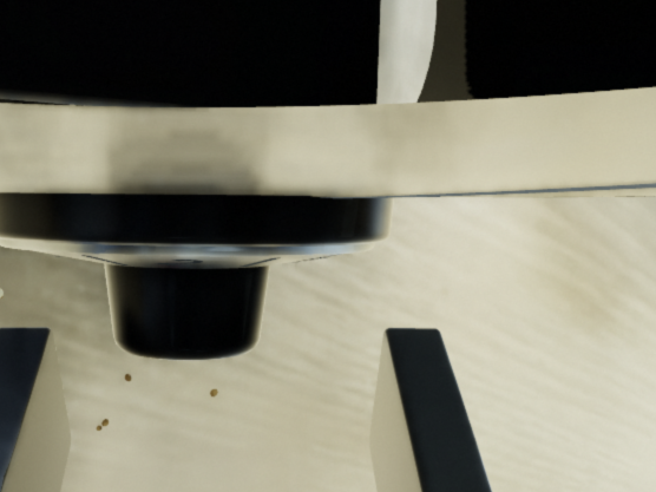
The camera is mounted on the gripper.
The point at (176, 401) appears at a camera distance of 157 mm.
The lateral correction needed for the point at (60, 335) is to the left.
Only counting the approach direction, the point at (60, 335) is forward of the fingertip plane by 33 mm.
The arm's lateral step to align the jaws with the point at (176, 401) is 10 mm left.
